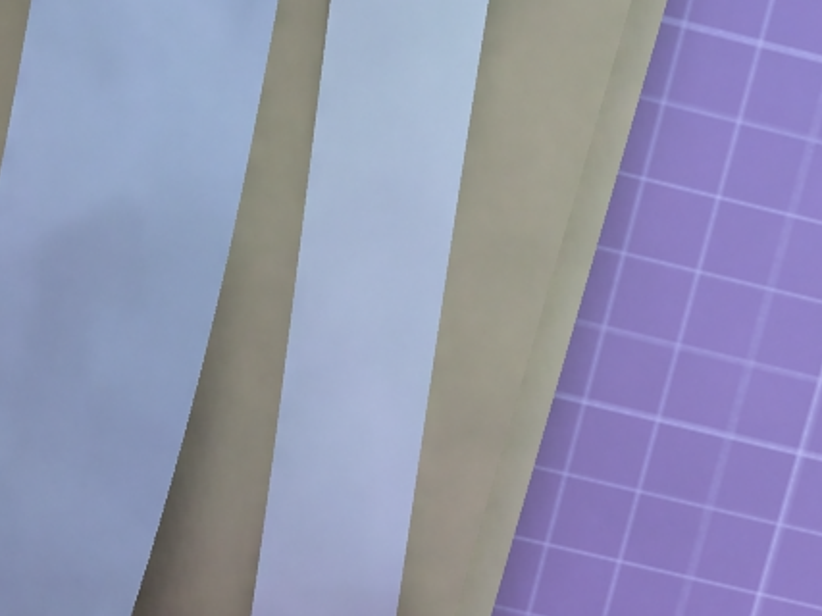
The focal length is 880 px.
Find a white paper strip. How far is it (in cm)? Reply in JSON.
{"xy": [357, 453], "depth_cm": 11.3}
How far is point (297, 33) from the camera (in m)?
0.109
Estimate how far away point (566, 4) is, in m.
0.109
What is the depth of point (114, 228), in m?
0.110
